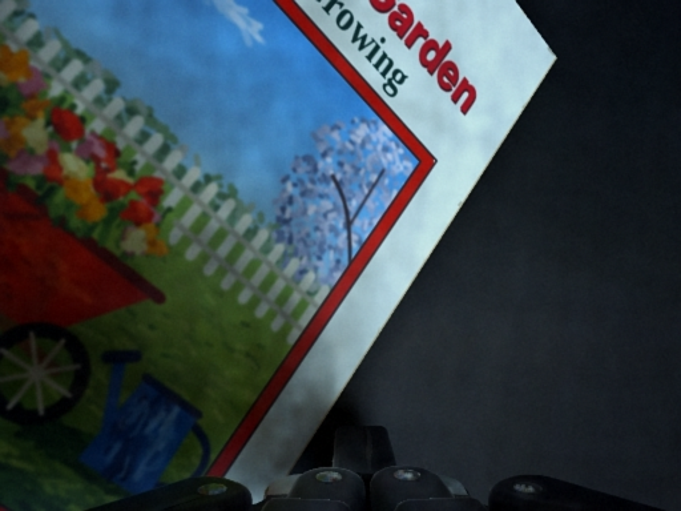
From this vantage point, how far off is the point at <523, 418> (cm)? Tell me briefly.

Approximately 19.3 centimetres.

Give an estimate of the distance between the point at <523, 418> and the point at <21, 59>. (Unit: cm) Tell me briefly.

14.8 centimetres or so.

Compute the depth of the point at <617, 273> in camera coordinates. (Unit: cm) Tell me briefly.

That's 21.2 centimetres.

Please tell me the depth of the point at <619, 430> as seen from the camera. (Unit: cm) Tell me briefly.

I'd estimate 21.3 centimetres.

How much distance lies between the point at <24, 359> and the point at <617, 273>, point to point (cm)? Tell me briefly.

About 16.5 centimetres, straight-line.

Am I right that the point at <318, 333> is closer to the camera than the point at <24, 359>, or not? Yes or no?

no

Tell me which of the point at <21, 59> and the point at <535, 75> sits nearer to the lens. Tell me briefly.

The point at <21, 59> is closer.

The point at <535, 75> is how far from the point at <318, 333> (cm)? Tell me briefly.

About 8.8 centimetres, straight-line.

